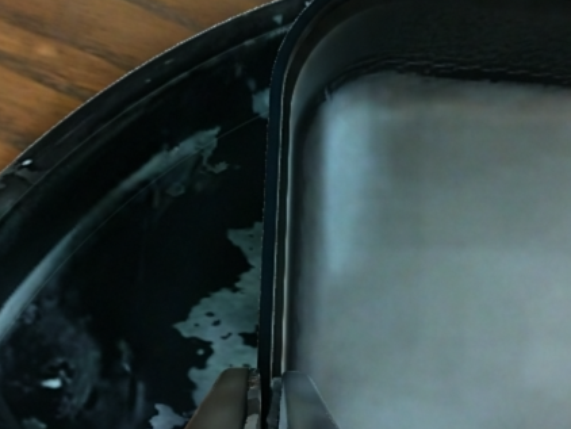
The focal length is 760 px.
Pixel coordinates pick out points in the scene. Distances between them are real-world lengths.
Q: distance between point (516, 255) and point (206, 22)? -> roughly 11.0 centimeters
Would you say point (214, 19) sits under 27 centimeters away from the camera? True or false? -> true
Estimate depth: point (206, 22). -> roughly 19.8 centimeters
